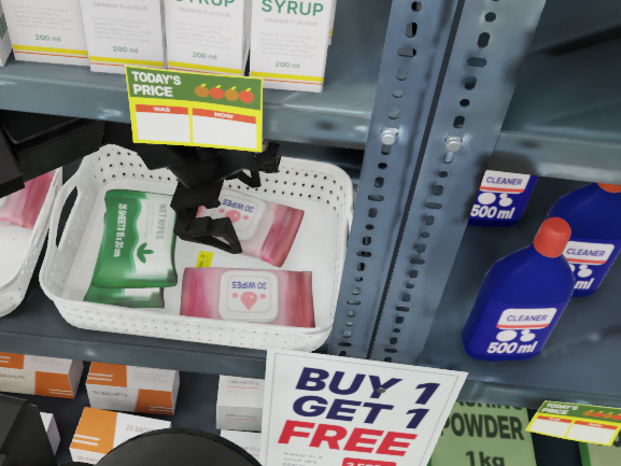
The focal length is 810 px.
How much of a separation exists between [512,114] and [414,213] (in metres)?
0.120

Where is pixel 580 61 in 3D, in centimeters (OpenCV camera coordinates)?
(23.7, -15.0, 70.6)

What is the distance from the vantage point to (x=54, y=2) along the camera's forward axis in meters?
0.594

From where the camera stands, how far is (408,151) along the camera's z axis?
0.653 metres

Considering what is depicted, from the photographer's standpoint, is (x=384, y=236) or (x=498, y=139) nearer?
(x=498, y=139)

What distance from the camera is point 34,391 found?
1.284 meters

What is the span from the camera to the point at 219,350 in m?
0.921

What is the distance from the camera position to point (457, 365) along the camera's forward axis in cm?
93.6

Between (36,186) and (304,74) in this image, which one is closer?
(304,74)

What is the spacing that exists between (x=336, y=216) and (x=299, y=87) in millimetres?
428

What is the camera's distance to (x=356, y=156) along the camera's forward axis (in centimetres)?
114.9

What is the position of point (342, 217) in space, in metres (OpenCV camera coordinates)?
(0.041, -0.019, 1.015)

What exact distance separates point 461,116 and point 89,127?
393 millimetres

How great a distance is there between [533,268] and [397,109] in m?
0.277

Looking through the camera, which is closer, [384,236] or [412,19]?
[412,19]

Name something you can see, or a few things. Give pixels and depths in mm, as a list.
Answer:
- blue cleaner bottle [502,329]: 889 mm

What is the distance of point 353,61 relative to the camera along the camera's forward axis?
67.6cm

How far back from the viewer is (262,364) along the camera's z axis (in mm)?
922
